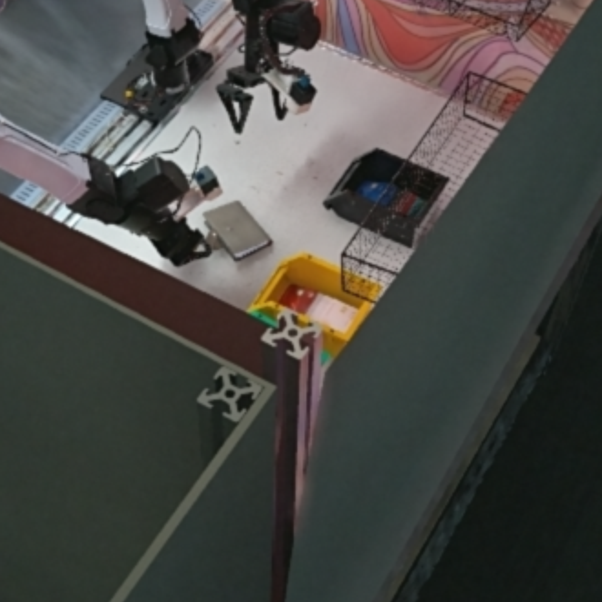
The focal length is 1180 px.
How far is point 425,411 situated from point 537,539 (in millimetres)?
1428

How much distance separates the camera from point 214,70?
2.23m

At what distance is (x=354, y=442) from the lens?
36.18 inches

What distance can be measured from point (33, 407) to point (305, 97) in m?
1.02

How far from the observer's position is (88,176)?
167.4 cm

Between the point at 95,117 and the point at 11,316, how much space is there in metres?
1.34

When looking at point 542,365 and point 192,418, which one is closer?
point 192,418

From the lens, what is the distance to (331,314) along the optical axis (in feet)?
6.15

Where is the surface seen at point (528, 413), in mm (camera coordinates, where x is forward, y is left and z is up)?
(2687, -520, -257)

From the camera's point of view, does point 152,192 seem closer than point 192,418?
No

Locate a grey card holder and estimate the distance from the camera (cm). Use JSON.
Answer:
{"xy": [230, 230], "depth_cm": 196.5}

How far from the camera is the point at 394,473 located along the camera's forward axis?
3.931 feet

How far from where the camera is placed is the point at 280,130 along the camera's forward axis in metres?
2.14

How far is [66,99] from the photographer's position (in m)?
2.17

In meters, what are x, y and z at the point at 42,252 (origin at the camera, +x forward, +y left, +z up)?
(0.847, 0.186, 0.035)

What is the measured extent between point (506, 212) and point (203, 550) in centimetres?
45.1

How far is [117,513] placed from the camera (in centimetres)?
104.7

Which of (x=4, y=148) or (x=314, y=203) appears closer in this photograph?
(x=4, y=148)
